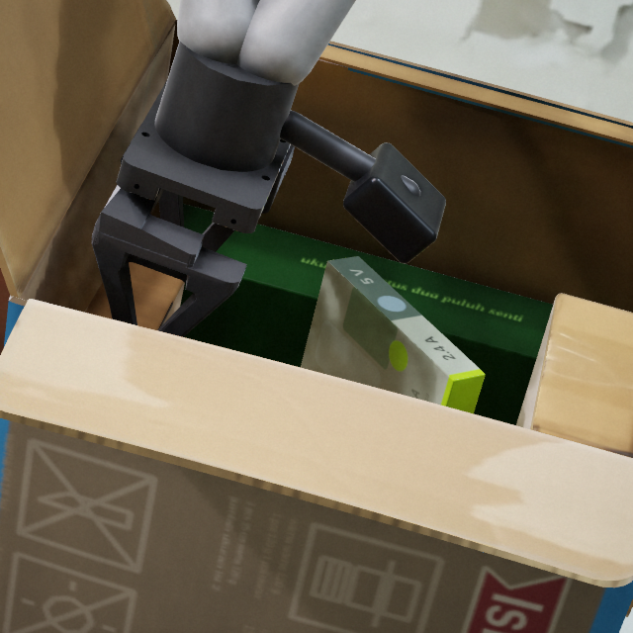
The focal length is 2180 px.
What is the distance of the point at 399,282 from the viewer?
1.166 meters

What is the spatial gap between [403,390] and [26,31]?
249 mm

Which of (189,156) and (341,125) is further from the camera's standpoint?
(341,125)

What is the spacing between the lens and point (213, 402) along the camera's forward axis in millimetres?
857

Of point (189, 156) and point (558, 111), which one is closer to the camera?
point (189, 156)

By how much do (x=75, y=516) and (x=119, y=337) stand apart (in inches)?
5.03

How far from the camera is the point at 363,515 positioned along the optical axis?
2.648 ft

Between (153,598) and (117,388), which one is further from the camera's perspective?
(153,598)

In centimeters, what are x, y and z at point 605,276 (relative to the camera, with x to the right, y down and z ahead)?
(15.4, -2.1, 116.1)

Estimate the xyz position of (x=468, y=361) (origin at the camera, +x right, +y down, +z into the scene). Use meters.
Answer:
(0.072, 0.021, 1.037)

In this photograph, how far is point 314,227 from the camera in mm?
1182

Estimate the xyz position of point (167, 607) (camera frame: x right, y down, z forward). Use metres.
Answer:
(-0.069, 0.135, 1.013)

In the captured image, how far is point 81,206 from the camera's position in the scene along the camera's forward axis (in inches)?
39.90

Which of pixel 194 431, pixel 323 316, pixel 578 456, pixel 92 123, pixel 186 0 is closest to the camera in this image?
pixel 194 431

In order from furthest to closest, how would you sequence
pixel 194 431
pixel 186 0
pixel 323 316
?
pixel 323 316, pixel 186 0, pixel 194 431

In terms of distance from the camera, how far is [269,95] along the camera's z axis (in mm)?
955

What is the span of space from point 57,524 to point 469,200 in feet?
0.967

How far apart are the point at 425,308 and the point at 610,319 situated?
0.124 meters

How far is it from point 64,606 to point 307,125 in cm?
25.5

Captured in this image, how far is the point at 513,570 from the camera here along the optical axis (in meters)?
0.956

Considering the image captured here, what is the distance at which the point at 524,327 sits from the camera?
3.789 ft

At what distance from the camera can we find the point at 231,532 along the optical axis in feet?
3.204

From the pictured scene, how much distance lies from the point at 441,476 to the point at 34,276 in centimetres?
21.8
